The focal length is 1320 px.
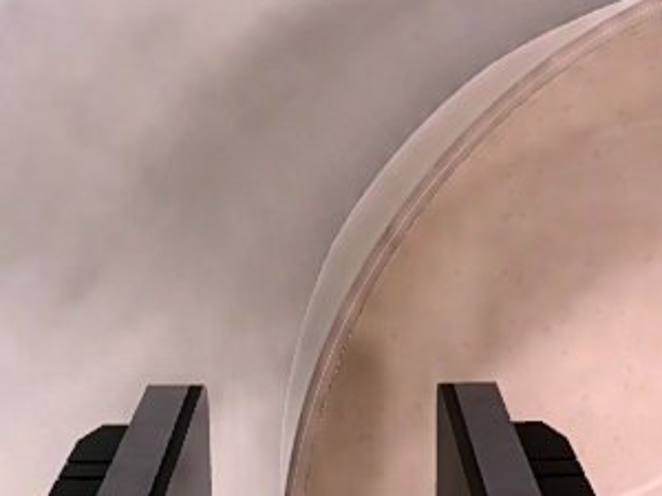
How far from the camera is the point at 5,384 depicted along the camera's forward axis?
16.6 centimetres

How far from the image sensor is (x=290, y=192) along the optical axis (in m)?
0.177

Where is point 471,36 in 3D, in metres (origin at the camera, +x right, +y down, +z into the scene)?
(0.019, -0.029, 0.178)

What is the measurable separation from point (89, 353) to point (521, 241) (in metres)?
0.061

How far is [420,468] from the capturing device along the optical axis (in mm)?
185

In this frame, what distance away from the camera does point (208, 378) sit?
7.08 inches

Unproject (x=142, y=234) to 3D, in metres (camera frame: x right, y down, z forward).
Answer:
(-0.024, -0.002, 0.170)

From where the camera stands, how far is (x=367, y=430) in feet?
0.586

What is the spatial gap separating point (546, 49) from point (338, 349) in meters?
0.036

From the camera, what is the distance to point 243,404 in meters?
0.183

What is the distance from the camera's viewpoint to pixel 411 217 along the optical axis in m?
0.123

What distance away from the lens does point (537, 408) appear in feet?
0.632

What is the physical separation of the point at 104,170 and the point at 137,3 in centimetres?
2.1

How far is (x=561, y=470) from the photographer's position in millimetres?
140

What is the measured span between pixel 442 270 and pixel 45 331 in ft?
0.176

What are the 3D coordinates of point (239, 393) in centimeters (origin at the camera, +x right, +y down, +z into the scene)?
(-1.3, 2.0, 18.3)
